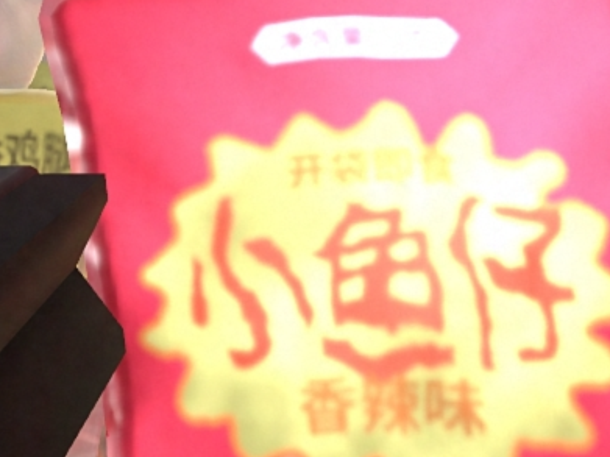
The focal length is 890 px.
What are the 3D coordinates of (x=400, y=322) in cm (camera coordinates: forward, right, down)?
(10.5, 1.1, 1.1)

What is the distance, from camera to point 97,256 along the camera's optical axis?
117 millimetres

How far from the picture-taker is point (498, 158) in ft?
0.357

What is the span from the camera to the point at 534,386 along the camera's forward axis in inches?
3.96

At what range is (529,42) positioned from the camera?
11.4 cm

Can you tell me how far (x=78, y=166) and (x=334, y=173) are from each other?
1.35 inches

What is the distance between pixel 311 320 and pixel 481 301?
0.068 feet

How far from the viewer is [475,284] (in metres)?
0.104

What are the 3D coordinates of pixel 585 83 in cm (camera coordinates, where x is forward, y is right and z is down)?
(11.3, 3.6, -1.9)

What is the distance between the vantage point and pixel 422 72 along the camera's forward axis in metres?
0.113

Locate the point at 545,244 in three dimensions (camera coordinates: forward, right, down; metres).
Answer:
(0.106, 0.029, 0.002)

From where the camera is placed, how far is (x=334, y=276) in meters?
0.108

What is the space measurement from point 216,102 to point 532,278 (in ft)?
0.148

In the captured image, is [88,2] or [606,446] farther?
[88,2]

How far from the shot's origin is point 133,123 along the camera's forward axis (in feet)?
0.380

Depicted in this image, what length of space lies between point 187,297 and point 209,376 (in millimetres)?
10

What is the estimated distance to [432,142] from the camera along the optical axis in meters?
0.110

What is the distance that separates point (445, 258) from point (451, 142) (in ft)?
0.049
